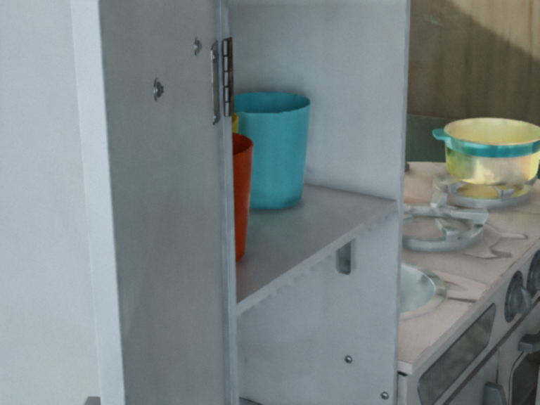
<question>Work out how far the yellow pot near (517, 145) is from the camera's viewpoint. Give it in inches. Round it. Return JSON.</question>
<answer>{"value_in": 48}</answer>
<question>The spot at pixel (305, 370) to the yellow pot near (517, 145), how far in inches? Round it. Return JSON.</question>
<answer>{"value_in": 18}</answer>
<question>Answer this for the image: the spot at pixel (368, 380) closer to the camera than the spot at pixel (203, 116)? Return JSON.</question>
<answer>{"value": false}</answer>
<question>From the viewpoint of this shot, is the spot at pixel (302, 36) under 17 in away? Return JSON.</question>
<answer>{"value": false}</answer>
